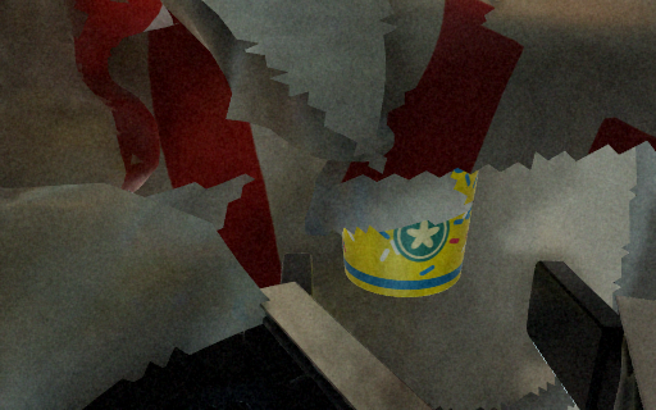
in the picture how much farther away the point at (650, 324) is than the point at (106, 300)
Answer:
0.9 inches
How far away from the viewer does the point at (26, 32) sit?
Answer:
5.3 inches
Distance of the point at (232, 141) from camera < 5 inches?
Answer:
No
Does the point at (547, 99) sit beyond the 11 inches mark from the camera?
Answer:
No
